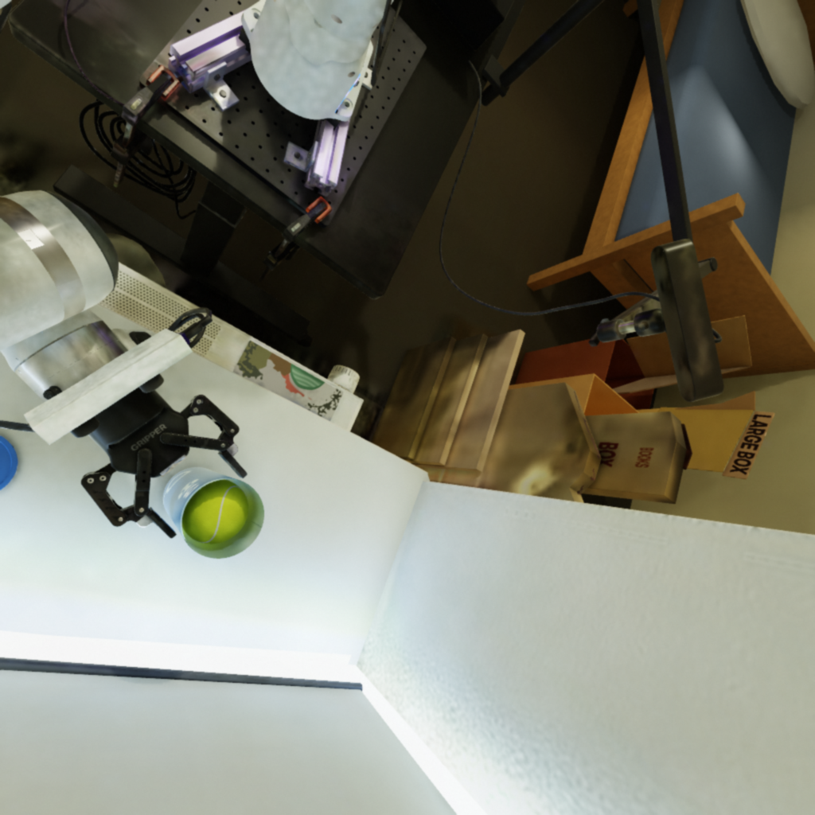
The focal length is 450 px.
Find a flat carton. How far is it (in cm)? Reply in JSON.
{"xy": [482, 389], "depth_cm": 131.1}
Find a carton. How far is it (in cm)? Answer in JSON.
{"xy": [645, 445], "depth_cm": 91.6}
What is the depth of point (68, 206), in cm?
35.2
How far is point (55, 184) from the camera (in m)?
1.084
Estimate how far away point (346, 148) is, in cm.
77.6
